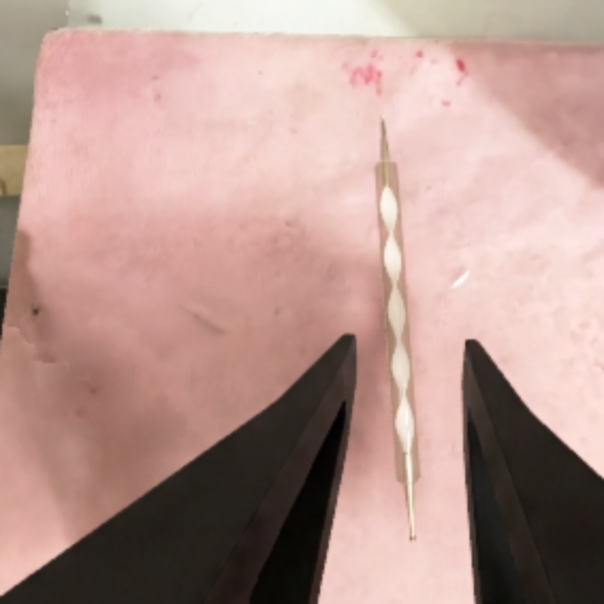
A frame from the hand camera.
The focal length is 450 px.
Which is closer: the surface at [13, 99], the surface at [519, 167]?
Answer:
The surface at [519, 167]
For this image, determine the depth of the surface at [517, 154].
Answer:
About 131 millimetres
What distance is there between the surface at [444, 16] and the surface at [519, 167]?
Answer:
About 64 millimetres
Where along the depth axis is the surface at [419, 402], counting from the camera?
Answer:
About 148 millimetres
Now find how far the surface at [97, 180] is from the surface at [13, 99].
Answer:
About 783 millimetres
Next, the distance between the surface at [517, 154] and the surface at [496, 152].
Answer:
About 7 millimetres
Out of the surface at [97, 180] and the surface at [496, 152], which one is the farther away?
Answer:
The surface at [97, 180]
